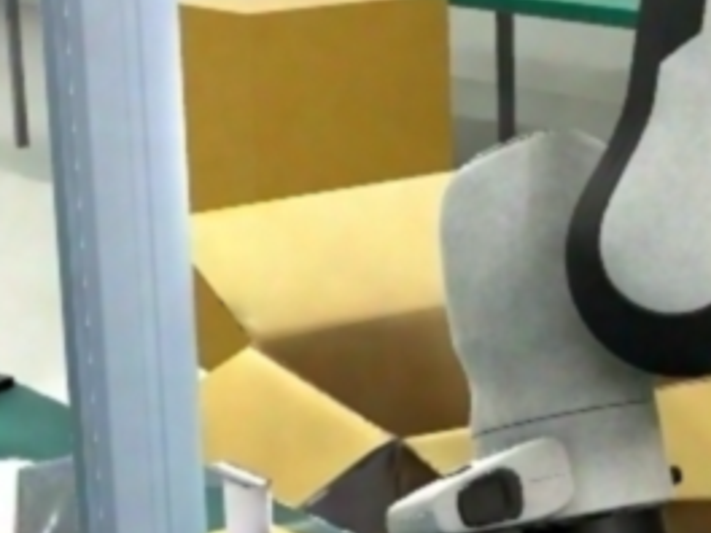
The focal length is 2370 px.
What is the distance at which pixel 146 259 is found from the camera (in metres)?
0.934

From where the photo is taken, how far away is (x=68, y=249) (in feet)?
3.082

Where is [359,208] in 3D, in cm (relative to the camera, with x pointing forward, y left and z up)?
(225.2, -0.4, 5.5)

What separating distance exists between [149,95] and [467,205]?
0.215 meters

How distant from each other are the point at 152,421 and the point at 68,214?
0.293 feet

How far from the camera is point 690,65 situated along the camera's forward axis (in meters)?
0.983

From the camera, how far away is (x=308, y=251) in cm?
218.7

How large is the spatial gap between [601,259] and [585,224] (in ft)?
0.063

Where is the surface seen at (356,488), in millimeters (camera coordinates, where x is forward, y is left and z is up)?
(1864, -1, -175)

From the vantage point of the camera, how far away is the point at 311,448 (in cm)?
184.2

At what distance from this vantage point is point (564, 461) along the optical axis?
1052 millimetres

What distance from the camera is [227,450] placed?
1.918 meters

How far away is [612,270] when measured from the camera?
0.971m

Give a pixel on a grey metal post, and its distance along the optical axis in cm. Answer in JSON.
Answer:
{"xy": [122, 243], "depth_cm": 92.4}
